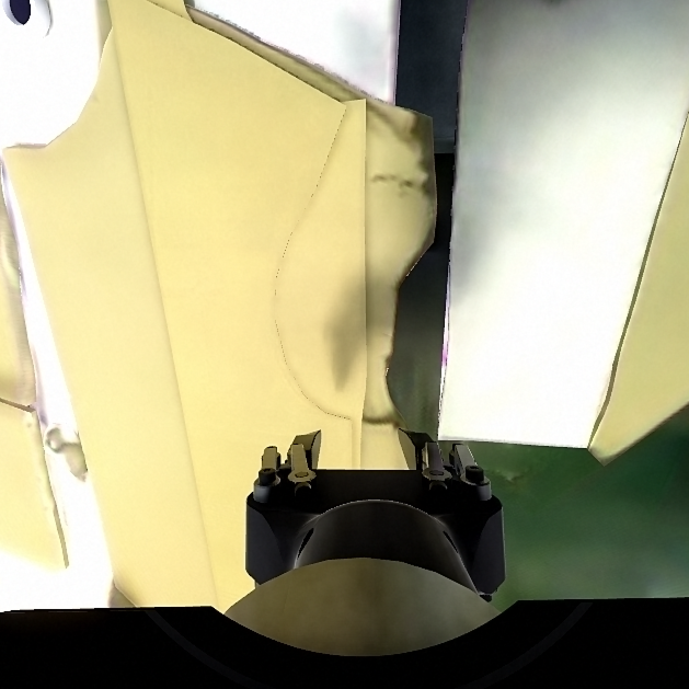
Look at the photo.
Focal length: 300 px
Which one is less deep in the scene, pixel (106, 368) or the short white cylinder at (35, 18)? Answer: Looks like the short white cylinder at (35, 18).
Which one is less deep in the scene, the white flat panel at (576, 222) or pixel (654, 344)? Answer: Looks like the white flat panel at (576, 222).
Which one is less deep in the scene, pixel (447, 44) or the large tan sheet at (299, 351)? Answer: Looks like the large tan sheet at (299, 351).
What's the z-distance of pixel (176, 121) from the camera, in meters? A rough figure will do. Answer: The depth is 0.19 m.
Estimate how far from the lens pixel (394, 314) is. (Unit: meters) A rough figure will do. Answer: It's roughly 0.23 m from the lens.
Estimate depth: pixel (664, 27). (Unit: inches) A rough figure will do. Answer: The camera is 8 in from pixel (664, 27).
